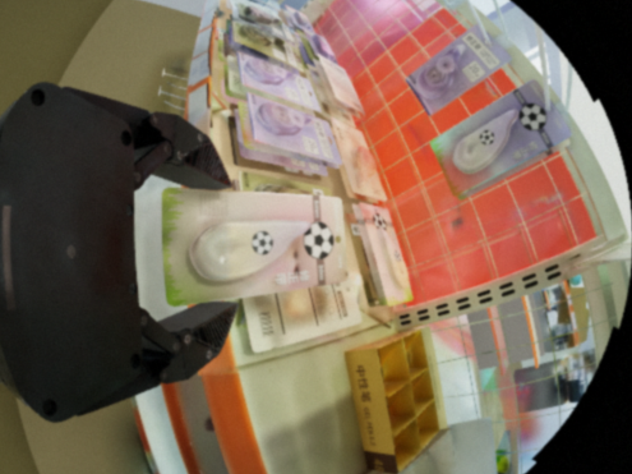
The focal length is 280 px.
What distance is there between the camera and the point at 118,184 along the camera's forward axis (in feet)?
0.214

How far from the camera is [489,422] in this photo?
0.296 meters

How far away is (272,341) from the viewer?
0.253 m

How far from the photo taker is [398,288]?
0.391m

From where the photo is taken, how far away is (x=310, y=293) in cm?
30.7

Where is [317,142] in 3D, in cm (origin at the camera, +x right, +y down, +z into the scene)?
(0.2, -13.3, 37.2)

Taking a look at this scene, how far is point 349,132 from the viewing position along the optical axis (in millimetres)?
484

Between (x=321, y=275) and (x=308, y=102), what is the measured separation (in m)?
0.301

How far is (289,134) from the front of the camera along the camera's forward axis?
334mm

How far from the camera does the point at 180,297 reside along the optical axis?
0.552 feet

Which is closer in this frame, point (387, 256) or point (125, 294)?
point (125, 294)

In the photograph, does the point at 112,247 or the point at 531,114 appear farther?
the point at 531,114

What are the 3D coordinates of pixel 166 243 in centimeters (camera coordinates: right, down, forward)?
(-9.8, 0.4, 16.3)

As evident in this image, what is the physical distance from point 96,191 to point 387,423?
336 millimetres

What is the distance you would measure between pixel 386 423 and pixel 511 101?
39.5 centimetres

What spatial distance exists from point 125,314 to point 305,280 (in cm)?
17.3

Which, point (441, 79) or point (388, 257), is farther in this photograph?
point (388, 257)
